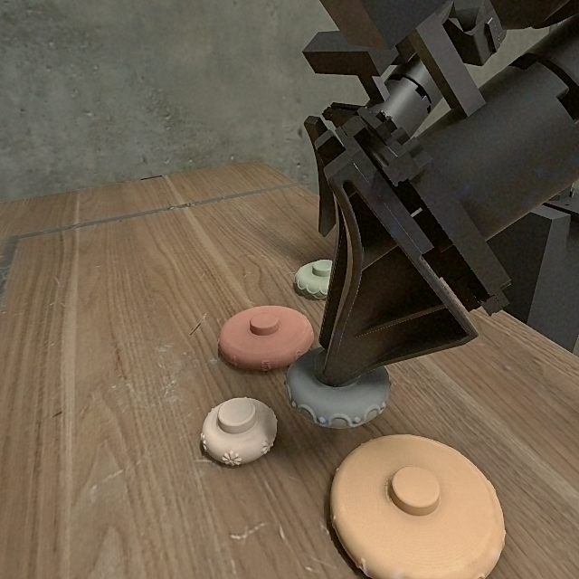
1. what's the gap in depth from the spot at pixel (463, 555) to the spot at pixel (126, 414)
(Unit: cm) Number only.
12.2
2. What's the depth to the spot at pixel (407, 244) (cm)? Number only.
17.6
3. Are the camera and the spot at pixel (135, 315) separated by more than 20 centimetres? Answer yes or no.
Yes
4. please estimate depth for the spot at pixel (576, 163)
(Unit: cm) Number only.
17.1
